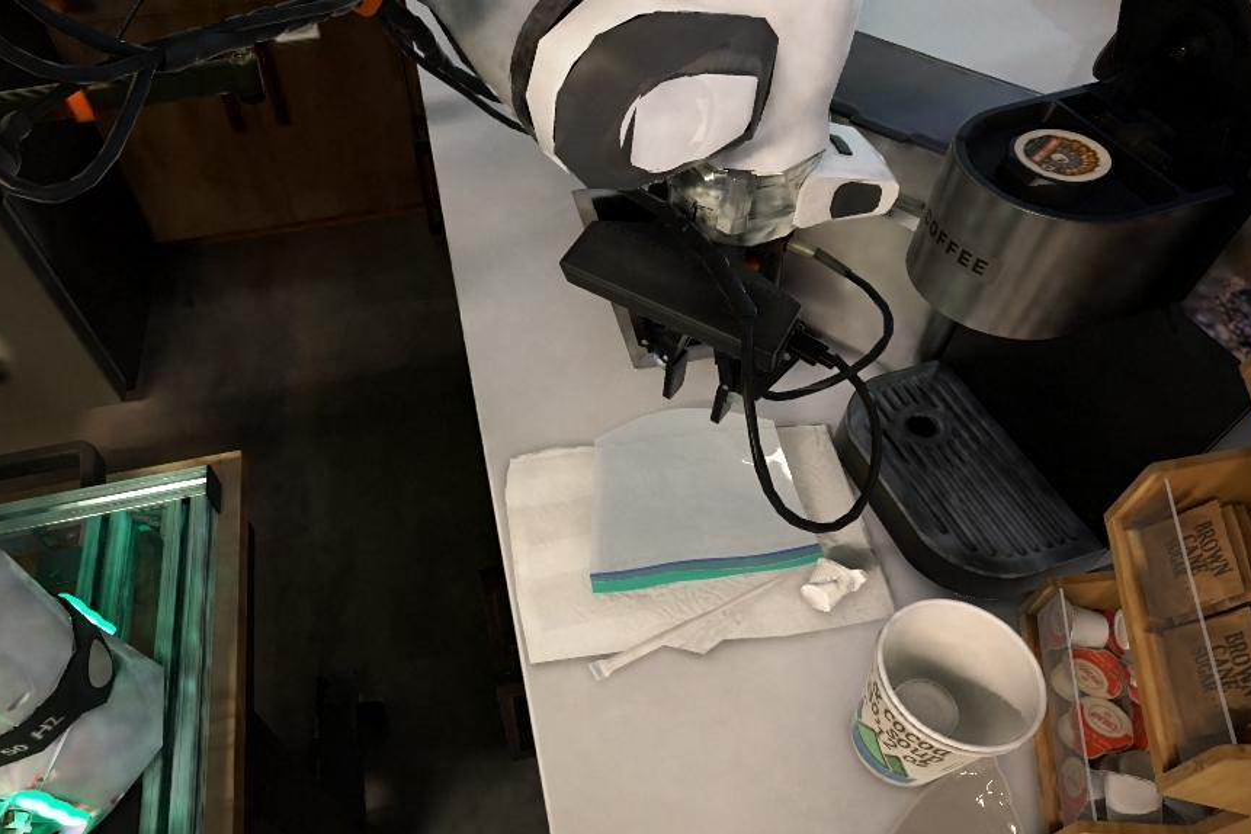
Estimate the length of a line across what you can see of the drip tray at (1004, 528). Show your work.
True span ≈ 19.7 cm
Edges: (870, 377), (1040, 571)
Span in the image = sqrt((1040 - 870)^2 + (571 - 377)^2) = 258 px
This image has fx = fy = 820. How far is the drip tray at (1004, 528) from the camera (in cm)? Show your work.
Distance from the camera = focal length * true span / span in the image = 820 * 19.7 / 258 = 62.6 cm
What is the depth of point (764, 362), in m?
0.426
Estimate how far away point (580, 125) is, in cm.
36.5
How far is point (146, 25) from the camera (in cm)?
179.3
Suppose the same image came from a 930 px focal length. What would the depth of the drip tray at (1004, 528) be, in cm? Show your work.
Distance from the camera = focal length * true span / span in the image = 930 * 19.7 / 258 = 71.0 cm
